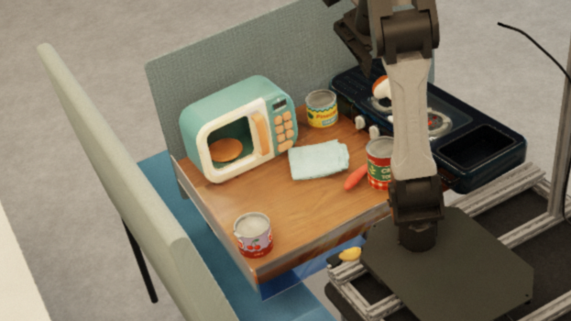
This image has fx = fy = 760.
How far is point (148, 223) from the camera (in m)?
1.26
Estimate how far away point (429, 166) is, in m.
1.19
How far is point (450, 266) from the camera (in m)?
1.23
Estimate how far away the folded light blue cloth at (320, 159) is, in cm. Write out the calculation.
Real span ≈ 12.5 cm
Edge pixels: (289, 165), (349, 154)
Span in the image = √((349 - 289)² + (165 - 154)²) = 61 px
Depth = focal length · real span / span in the image = 760 · 12.5 / 61 = 155.7 cm
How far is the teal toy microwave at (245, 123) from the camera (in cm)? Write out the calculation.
Real span ≈ 24.2 cm
Edge pixels: (186, 153), (292, 100)
Span in the image = √((292 - 186)² + (153 - 100)²) = 119 px
Depth = focal length · real span / span in the image = 760 · 24.2 / 119 = 154.6 cm
